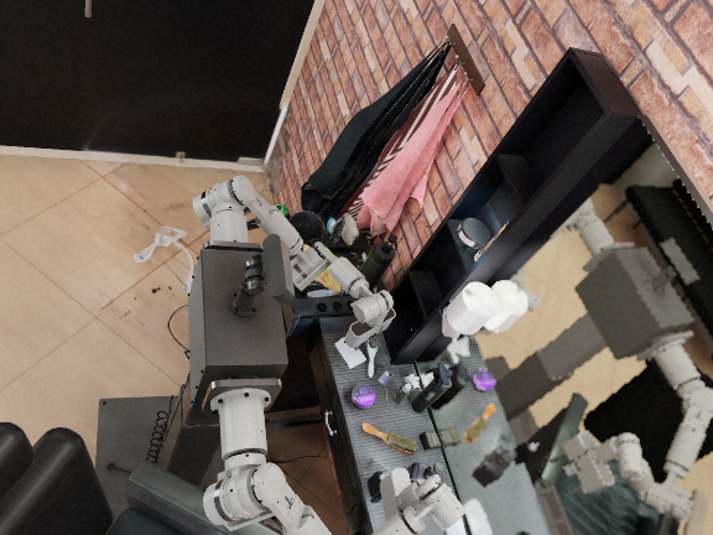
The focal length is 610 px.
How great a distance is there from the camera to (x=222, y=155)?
3.531 meters

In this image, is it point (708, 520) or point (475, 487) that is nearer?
point (708, 520)

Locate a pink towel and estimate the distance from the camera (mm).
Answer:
(384, 214), 2109 mm

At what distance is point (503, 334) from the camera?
64.73 inches

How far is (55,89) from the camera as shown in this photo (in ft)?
9.604

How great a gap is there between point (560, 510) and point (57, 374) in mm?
2081

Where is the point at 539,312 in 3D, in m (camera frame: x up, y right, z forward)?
(-0.114, 0.461, 1.512)

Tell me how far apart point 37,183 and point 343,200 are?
1716mm

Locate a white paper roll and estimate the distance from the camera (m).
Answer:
(479, 299), 1.676 m

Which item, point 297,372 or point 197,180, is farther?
point 197,180

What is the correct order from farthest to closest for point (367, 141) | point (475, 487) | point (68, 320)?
1. point (68, 320)
2. point (367, 141)
3. point (475, 487)

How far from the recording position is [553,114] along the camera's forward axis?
145.6 centimetres

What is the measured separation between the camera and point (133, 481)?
1.780m

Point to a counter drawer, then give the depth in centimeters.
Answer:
[326,401], 203.1 centimeters

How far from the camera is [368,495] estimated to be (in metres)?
1.777

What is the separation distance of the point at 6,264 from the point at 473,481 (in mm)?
2233

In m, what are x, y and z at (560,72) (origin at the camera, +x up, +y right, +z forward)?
(0.436, 0.456, 1.337)

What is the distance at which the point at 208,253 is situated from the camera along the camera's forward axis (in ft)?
4.786

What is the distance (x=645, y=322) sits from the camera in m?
1.220

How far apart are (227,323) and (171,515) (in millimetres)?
828
